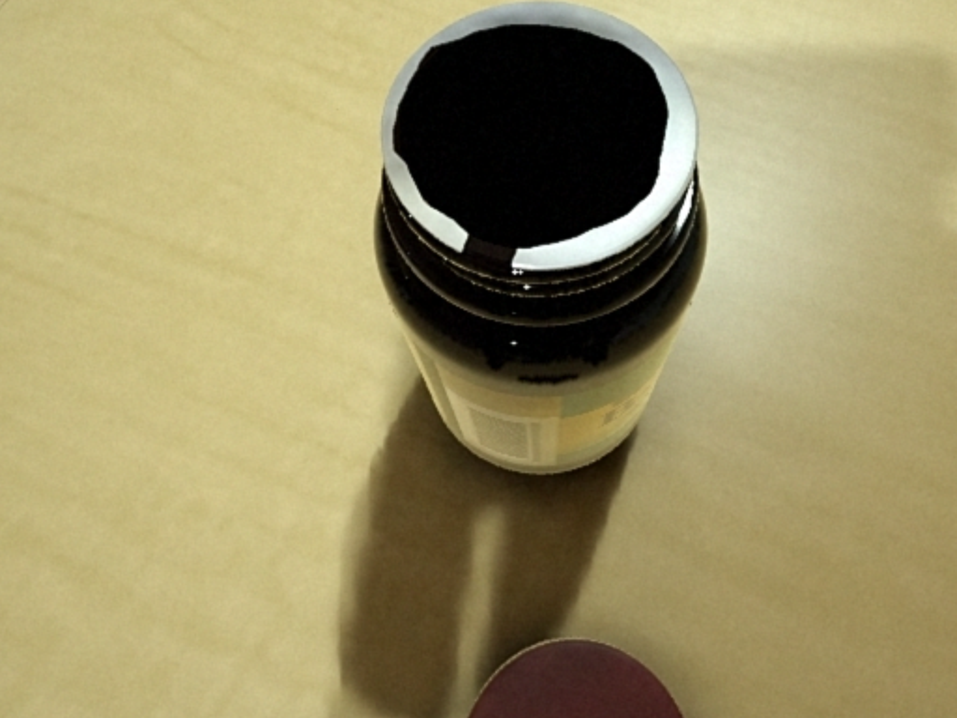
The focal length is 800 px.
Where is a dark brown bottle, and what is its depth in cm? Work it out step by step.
Location: (535, 333)
Opposite edges: (374, 237), (707, 237)
Span in pixels = 707 - 374 = 333 px
Real span ≈ 4.4 cm
Distance from the camera = focal length · real span / span in pixels = 800 · 4.4 / 333 = 10.6 cm
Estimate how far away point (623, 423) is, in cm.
14.2
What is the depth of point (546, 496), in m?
0.161
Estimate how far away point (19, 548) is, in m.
0.157
